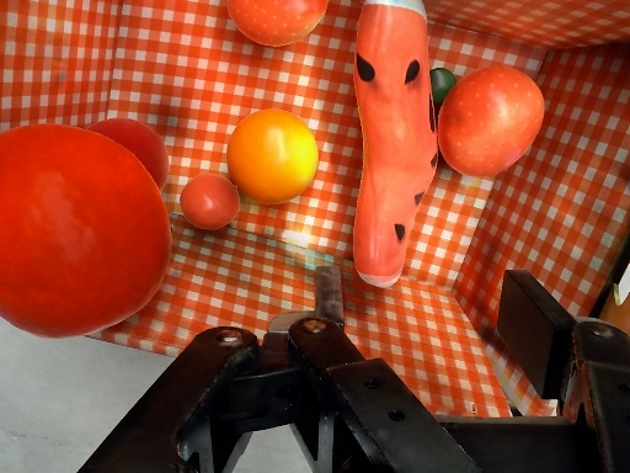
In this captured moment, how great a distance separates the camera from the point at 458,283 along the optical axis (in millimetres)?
292

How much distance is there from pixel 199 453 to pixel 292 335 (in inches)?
1.27

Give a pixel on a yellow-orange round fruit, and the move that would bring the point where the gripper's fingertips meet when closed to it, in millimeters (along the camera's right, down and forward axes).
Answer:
[287,164], offset (-46, -52, 82)

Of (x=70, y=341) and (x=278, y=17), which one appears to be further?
(x=70, y=341)

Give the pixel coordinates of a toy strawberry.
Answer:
[505,120]

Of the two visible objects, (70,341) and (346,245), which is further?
(70,341)

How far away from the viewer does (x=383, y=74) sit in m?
0.214

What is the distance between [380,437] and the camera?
8.1 centimetres

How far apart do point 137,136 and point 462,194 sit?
0.164 meters

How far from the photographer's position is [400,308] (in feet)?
0.900

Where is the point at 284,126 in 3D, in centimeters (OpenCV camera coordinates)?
(-1.4, -5.2, 25.2)

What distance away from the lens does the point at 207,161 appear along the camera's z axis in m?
0.287

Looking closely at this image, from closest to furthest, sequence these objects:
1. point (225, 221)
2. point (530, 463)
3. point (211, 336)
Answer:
point (530, 463)
point (211, 336)
point (225, 221)

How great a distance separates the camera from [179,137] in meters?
0.283

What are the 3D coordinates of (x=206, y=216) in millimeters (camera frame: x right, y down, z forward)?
(-53, -10, 259)

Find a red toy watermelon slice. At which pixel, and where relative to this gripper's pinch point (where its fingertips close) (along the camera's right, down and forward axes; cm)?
(411, 158), offset (0.9, -5.2, 5.9)

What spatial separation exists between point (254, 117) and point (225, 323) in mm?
98

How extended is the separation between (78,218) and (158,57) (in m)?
0.129

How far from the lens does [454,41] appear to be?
0.849 feet

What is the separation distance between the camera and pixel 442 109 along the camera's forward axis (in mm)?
242
